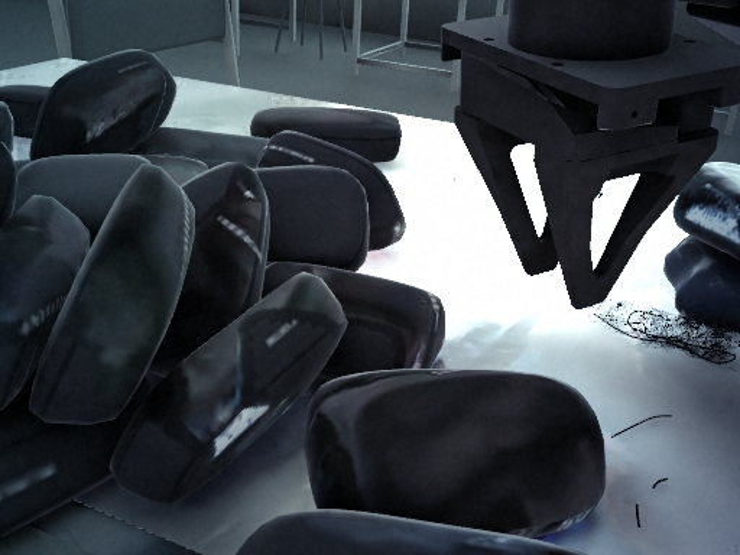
please estimate depth for the black pouch at (260,370)
Roughly 34.0 centimeters.

Pixel (405,373) or pixel (72,83): which one is farther away from the camera?
Pixel (72,83).

Camera-to-pixel (181,474) range?
Roughly 31.8 centimeters.

Please report the distance between the lens and pixel (45,208).
Roughly 37.8 centimeters.

How far from the camera would you say pixel (314,427) is?
Roughly 34.8 centimeters.

Tell me how far into the scene pixel (487,145) sits, measured from the camera.
Roughly 31.9 centimeters.

what depth is pixel (148,216) at
Roughly 33.7 centimeters.

